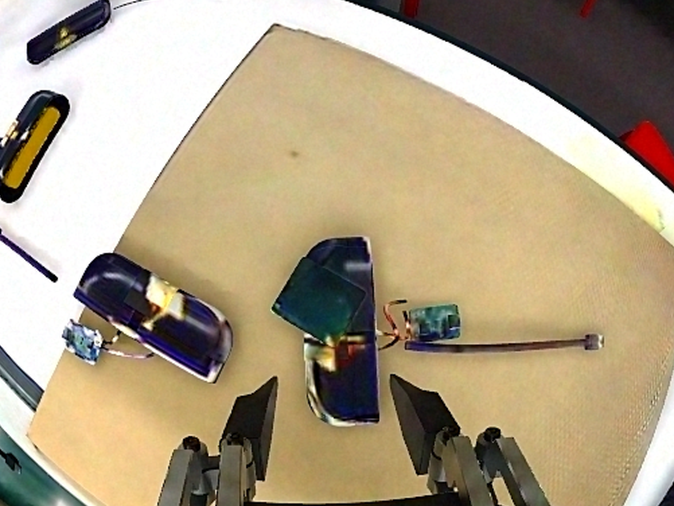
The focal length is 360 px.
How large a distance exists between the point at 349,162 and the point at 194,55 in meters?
0.152

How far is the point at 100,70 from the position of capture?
0.225 m

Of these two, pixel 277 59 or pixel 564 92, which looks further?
pixel 564 92

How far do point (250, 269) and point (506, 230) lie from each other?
163mm

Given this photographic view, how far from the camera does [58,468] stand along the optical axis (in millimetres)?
161

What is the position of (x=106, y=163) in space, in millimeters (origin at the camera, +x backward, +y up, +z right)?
(-210, 61, -162)

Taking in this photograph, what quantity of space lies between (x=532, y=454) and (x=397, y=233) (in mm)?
176

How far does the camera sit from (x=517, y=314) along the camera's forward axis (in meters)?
0.206

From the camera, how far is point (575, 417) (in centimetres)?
19.5

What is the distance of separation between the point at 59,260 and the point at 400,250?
0.746 feet

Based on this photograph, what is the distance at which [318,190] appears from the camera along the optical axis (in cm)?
21.2

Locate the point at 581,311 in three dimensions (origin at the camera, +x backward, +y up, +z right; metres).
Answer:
(-0.210, -0.044, 0.172)

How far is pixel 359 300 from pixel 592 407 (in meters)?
0.194

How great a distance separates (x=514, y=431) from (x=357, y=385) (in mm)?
114

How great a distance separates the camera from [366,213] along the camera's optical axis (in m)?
0.212

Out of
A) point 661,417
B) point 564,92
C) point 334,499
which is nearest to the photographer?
point 334,499

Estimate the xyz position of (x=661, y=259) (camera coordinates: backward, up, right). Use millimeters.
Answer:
(-224, -13, 285)

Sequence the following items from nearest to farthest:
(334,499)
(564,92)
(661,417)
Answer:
(334,499) < (661,417) < (564,92)

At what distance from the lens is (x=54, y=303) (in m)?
0.188

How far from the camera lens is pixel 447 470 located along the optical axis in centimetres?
8.7

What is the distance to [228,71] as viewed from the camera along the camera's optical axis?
23.0 centimetres

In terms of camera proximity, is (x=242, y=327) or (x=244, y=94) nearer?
(x=242, y=327)
